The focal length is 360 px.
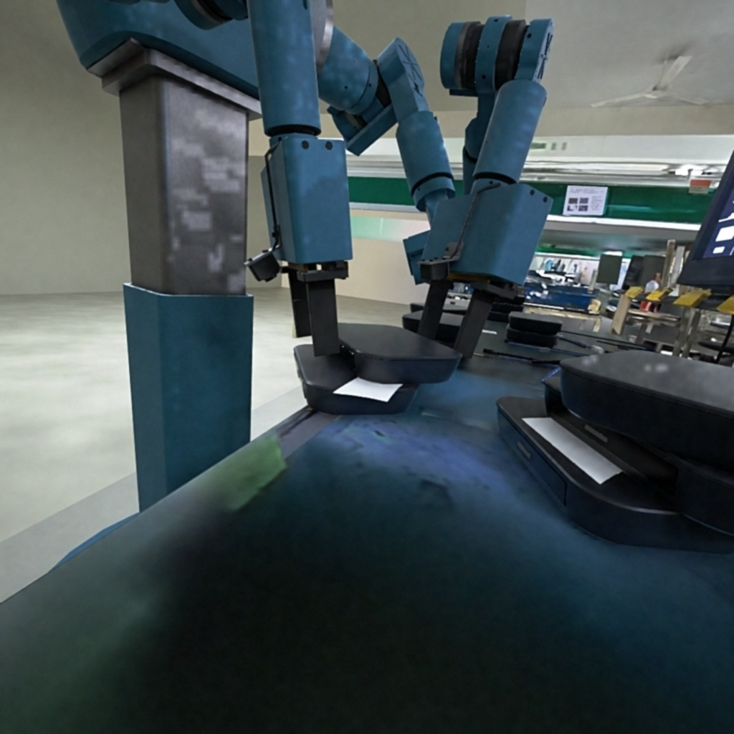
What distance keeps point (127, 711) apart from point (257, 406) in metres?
2.202

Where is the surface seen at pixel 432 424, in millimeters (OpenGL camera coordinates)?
(59, -52, -324)

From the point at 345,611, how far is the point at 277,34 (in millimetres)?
367

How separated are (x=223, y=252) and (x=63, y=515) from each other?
4.066 feet

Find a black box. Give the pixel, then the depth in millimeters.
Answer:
(683, 413), 165 millimeters

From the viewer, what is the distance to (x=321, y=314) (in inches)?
12.48

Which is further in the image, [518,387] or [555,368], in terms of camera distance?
[555,368]

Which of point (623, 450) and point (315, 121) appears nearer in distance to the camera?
point (623, 450)

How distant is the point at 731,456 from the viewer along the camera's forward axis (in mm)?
156

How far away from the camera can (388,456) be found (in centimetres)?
26.0

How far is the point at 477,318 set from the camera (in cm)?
37.6

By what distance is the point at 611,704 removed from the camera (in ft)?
0.392

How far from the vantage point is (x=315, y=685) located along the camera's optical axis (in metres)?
0.115

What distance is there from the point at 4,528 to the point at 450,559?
1554mm

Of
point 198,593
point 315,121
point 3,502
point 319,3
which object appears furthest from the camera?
point 3,502

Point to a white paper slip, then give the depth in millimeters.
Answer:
[557, 439], 248 millimeters

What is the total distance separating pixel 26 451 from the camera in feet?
4.985

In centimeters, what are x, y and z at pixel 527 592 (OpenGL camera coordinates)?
(7.1, -9.9, -15.9)

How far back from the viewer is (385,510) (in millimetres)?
202
